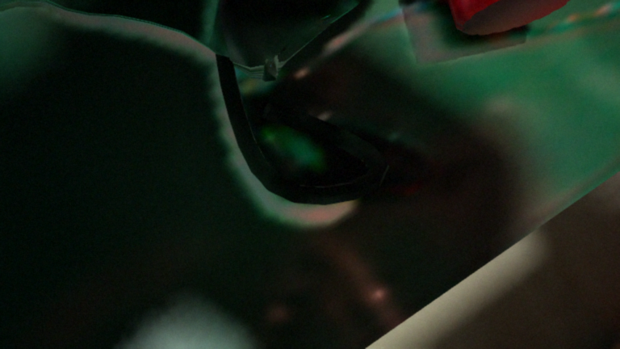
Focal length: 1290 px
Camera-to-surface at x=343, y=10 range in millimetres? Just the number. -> 372
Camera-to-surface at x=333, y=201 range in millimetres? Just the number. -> 361
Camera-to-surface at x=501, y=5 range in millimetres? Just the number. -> 364
